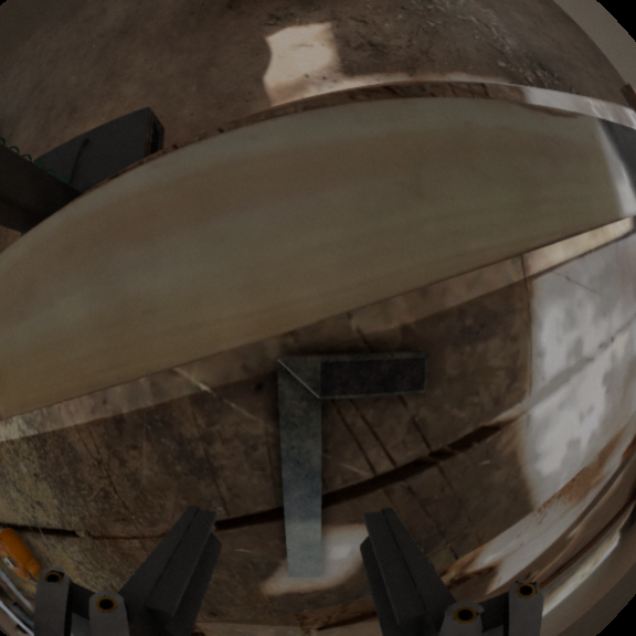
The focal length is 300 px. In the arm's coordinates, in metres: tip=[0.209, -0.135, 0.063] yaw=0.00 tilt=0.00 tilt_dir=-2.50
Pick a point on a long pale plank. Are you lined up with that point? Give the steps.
Long pale plank: at (148, 303)
Spot straight below the gripper: (295, 452)
Gap right in the picture: about -0.061 m
Gap up in the picture: about 0.096 m
Picture right, in the arm's axes = (cos(yaw), sin(yaw)) = (cos(0.00), sin(0.00)) = (1.000, 0.000)
Picture up, in the arm's axes = (-sin(yaw), cos(yaw)) = (0.000, 1.000)
Move = gap right * picture right + gap up * picture up = -0.061 * (1.000, 0.000) + 0.096 * (0.000, 1.000) = (-0.061, 0.096) m
Target = tip + move = (0.209, -0.135) + (-0.061, 0.096) = (0.148, -0.039) m
Length of the move = sqrt((-0.061)^2 + 0.096^2) = 0.114 m
Lined up (within 0.02 m)? 0.114 >= 0.02, so no
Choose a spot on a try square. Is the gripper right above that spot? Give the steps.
Try square: at (385, 372)
Spot straight below the gripper: (295, 452)
Gap right in the picture: about 0.058 m
Gap up in the picture: about 0.056 m
Picture right, in the arm's axes = (cos(yaw), sin(yaw)) = (cos(0.00), sin(0.00)) = (1.000, 0.000)
Picture up, in the arm's axes = (-sin(yaw), cos(yaw)) = (0.000, 1.000)
Move = gap right * picture right + gap up * picture up = 0.058 * (1.000, 0.000) + 0.056 * (0.000, 1.000) = (0.058, 0.056) m
Target = tip + move = (0.209, -0.135) + (0.058, 0.056) = (0.267, -0.079) m
Length of the move = sqrt(0.058^2 + 0.056^2) = 0.081 m
Lined up (within 0.02 m)? 0.081 >= 0.02, so no
